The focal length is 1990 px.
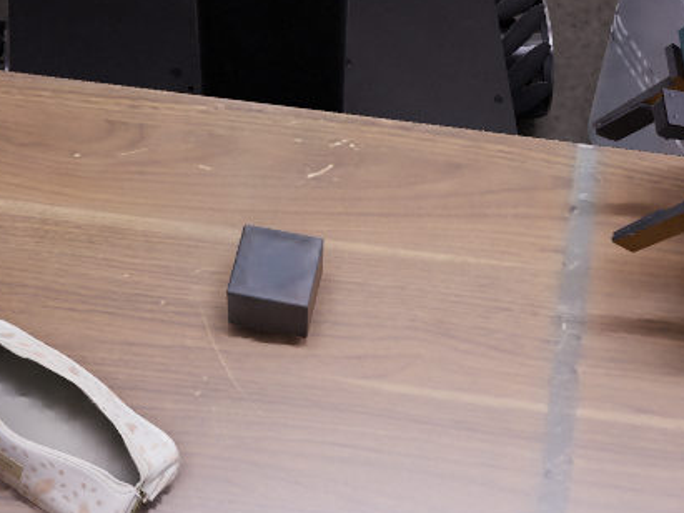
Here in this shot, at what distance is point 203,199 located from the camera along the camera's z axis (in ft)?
4.717

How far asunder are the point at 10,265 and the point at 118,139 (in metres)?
0.126

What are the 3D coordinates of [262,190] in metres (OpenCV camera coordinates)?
(-0.057, -0.047, 1.443)

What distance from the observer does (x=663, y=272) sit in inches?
55.85

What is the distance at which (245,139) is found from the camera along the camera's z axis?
146.4 cm

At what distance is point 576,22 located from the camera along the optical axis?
2.592 m

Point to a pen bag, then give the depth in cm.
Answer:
[9,375], 136.4 cm

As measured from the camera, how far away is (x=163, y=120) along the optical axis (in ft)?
4.820

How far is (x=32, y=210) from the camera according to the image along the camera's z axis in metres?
1.429

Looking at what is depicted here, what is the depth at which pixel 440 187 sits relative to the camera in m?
1.448

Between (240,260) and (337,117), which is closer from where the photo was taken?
(240,260)

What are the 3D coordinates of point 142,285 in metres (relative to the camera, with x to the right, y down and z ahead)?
(-0.139, 0.020, 1.402)

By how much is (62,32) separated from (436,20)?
418mm

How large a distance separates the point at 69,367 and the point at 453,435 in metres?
0.261

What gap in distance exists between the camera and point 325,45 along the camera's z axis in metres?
1.882

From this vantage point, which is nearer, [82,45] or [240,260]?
[240,260]

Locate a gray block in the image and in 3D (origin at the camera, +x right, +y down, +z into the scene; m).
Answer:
(282, 267), at (-0.041, 0.007, 1.358)

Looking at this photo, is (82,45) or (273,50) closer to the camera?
(273,50)

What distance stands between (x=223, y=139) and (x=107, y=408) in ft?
0.819
